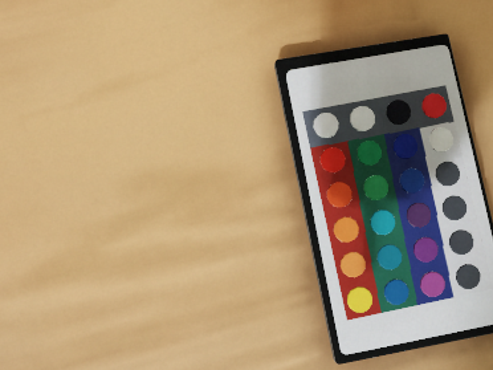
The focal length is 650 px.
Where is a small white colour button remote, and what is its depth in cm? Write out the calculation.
Position in the image: (395, 191)
Endpoints: (365, 46), (426, 347)
Size in pixels = sqrt((426 - 365)^2 + (347 - 46)^2) = 307 px
True size: about 9.2 cm
Distance from the camera = focal length * true size / size in pixels = 650 * 9.2 / 307 = 19.5 cm
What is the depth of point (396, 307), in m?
0.193
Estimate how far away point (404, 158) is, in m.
0.195
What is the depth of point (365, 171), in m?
0.194
